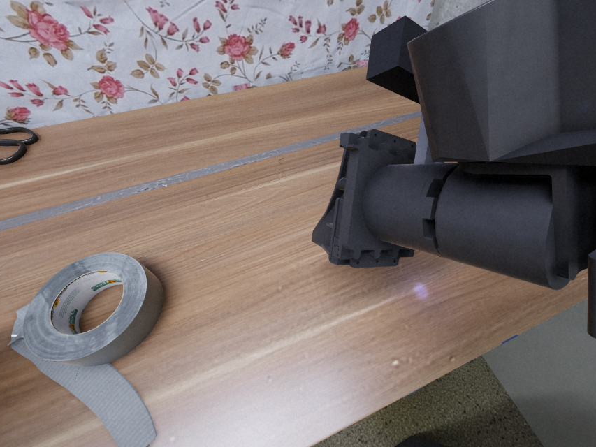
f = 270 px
farther object (the spot at pixel column 210, row 208 | the grey duct tape at column 103, row 345) ... the spot at pixel column 210, row 208
estimated 3D distance, the spot at pixel column 550, row 144 to the grey duct tape at column 103, row 345 ... 16.4in
the spot at pixel column 460, row 81 vs the spot at pixel column 187, row 211 nearer ... the spot at pixel column 460, row 81
depth reading for the spot at pixel column 554, row 61 ... 2.8in
the spot at pixel column 550, row 144 range from camera ... 3.1in
Distance (the spot at pixel column 210, row 208, the spot at pixel column 362, row 163) ... 14.5in
viewer distance to the spot at pixel column 362, row 163 ... 6.9in
point-to-point distance the spot at pixel column 187, row 211–the spot at pixel column 397, row 140 ... 15.5in
